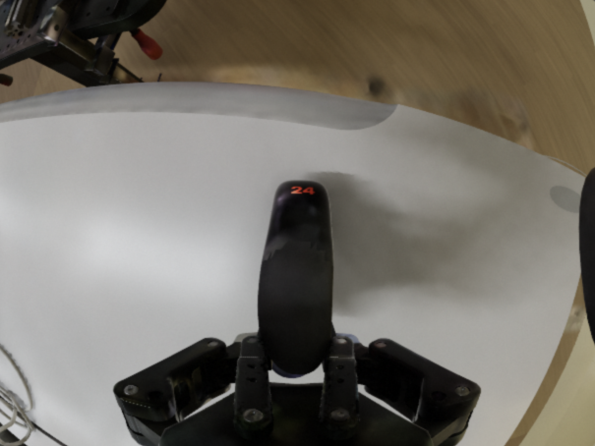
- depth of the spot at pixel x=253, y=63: 89.9 centimetres
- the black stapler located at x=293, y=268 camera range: 14.2 centimetres
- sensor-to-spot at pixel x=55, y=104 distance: 21.7 centimetres
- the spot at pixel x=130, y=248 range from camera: 22.9 centimetres
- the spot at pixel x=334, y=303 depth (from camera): 23.1 centimetres
